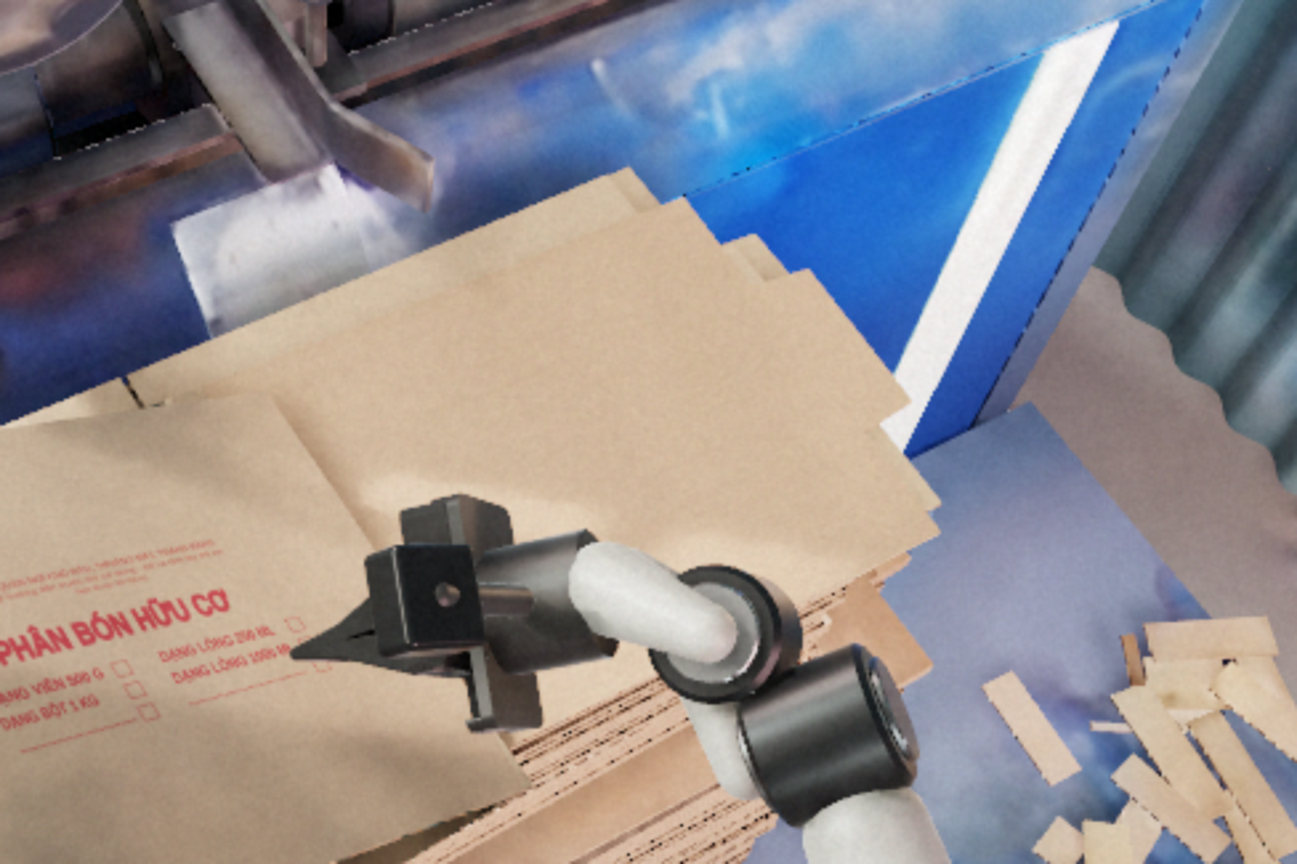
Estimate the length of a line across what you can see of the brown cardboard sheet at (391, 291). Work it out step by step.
Real size ≈ 32.1 cm
Edge pixels: (138, 398), (624, 194)
Size in the image = sqrt((624 - 138)^2 + (398 - 194)^2) = 527 px
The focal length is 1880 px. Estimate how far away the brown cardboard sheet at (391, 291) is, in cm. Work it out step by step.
Distance = focal length * real size / size in the image = 1880 * 32.1 / 527 = 114.5 cm
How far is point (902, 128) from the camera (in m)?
1.330
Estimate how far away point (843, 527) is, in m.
1.048
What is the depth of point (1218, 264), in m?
2.345
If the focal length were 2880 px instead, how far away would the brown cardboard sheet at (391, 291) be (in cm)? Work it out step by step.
Distance = focal length * real size / size in the image = 2880 * 32.1 / 527 = 175.4 cm
